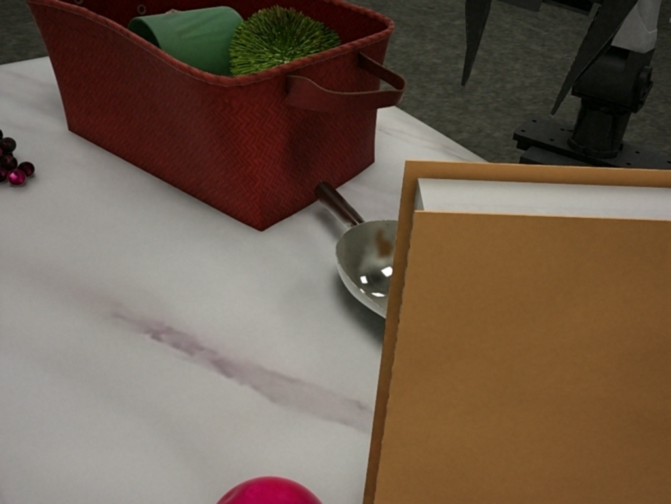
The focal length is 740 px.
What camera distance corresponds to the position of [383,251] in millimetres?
707

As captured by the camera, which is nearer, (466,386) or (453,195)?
(453,195)

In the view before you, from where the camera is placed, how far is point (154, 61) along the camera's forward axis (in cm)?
72.0

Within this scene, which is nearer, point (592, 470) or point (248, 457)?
point (592, 470)

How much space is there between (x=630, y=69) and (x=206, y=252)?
51.8 cm

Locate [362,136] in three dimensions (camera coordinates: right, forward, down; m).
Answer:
(0.031, 0.851, -0.133)

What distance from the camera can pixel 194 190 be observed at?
2.630 feet

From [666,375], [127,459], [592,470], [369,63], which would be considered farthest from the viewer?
[369,63]

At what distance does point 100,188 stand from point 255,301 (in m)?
0.26

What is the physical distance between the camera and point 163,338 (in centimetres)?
62.1

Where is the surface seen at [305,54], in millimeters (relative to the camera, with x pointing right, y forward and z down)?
(-30, 727, -194)

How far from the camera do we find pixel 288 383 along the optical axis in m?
0.59

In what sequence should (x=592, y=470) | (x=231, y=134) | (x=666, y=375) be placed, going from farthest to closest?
1. (x=231, y=134)
2. (x=592, y=470)
3. (x=666, y=375)

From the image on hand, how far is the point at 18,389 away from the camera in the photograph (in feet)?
1.86

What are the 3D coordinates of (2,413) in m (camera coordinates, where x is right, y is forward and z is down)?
(-0.246, 0.545, 0.119)

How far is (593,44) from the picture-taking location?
55.2 cm

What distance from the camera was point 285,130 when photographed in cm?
73.2

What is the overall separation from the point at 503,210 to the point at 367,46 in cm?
49.6

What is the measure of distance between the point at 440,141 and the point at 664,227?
68.0cm

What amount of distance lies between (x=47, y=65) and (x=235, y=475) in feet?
2.63

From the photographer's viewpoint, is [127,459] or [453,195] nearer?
[453,195]

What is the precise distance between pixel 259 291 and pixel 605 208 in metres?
0.41

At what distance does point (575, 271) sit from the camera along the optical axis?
1.026 feet
